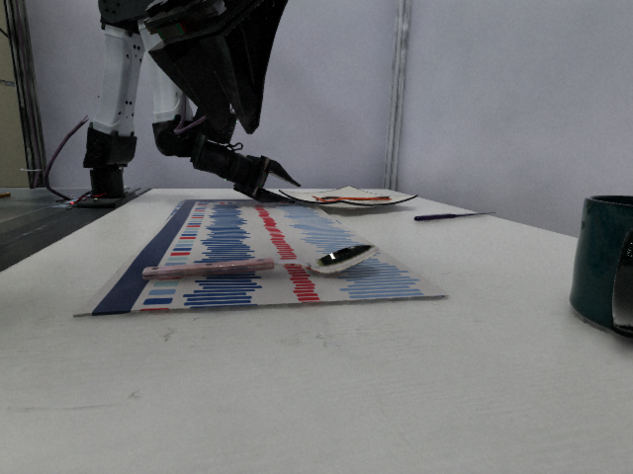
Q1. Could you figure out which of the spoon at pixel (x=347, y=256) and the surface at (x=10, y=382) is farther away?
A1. the spoon at pixel (x=347, y=256)

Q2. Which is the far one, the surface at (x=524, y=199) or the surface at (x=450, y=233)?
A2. the surface at (x=524, y=199)

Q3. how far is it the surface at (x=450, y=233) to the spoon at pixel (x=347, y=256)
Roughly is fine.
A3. ~26 centimeters

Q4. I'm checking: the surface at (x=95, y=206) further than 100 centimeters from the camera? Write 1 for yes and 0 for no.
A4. 0

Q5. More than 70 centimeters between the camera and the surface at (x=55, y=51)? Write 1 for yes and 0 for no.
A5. 1

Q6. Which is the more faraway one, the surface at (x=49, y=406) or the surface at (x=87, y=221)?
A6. the surface at (x=87, y=221)

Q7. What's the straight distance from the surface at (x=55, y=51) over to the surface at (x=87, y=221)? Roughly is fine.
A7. ~71 centimeters

